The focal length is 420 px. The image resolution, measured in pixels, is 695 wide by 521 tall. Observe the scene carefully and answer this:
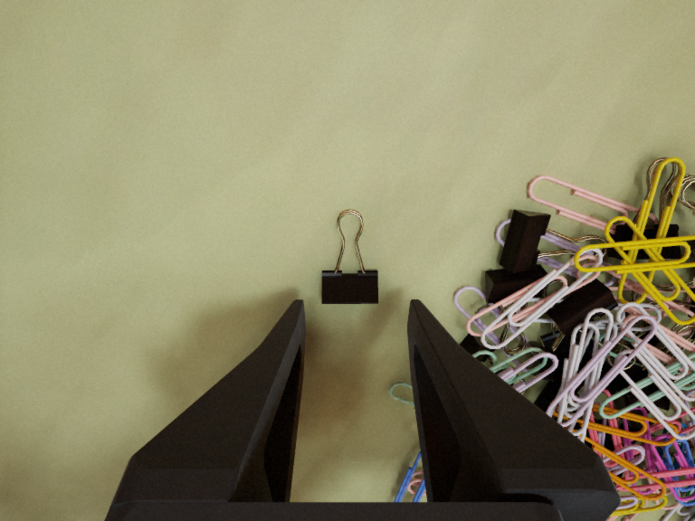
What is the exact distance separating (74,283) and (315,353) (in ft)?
0.302

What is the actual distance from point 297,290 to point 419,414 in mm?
61

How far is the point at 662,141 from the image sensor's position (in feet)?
0.449

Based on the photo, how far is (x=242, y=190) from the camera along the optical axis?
142mm

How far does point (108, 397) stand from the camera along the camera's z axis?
6.87 inches

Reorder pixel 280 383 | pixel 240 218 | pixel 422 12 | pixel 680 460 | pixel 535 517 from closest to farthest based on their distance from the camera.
pixel 535 517 → pixel 280 383 → pixel 422 12 → pixel 240 218 → pixel 680 460

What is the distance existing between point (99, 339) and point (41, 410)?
47 millimetres

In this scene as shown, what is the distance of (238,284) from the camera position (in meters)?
0.155

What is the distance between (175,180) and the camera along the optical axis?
0.141 metres

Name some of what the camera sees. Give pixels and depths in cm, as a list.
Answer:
- binder clip (347, 288): 15.0 cm

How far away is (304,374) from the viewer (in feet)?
0.559

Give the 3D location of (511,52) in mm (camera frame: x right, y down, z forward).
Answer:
(49, -62, 127)

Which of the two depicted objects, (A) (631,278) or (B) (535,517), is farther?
(A) (631,278)

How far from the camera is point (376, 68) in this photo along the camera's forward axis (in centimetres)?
12.8

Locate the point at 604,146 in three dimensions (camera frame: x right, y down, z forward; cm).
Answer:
(8.3, -3.7, 13.7)

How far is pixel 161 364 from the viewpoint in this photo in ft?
0.553

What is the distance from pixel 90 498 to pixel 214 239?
0.147 m

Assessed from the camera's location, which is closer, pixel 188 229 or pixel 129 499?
pixel 129 499
